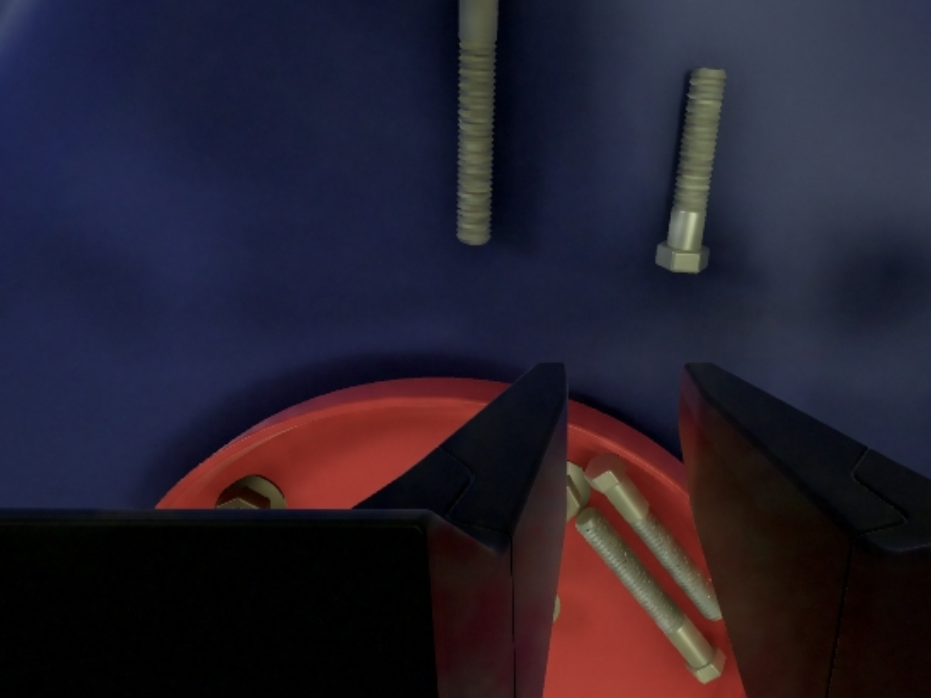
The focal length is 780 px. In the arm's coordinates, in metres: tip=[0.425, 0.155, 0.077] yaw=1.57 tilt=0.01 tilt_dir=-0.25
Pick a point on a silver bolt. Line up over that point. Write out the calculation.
Silver bolt: pixel (599, 532)
Spot straight below the gripper: (609, 321)
Gap right in the image: about -0.001 m
Gap up in the image: about -0.039 m
Image right, in the arm's axes = (cos(yaw), sin(yaw)) = (cos(1.57), sin(1.57)) = (0.001, 1.000)
Image up, in the arm's axes = (-sin(yaw), cos(yaw)) = (-1.000, 0.001)
Move = gap right * image right + gap up * image up = -0.001 * (0.001, 1.000) + (-0.039) * (-1.000, 0.001) = (0.039, -0.001) m
Goal = tip + move = (0.425, 0.155) + (0.039, -0.001) = (0.464, 0.154) m
Length of the move = sqrt(0.039^2 + (-0.001)^2) = 0.039 m
Lined up before moving (within 0.02 m)? 0.039 >= 0.02, so no
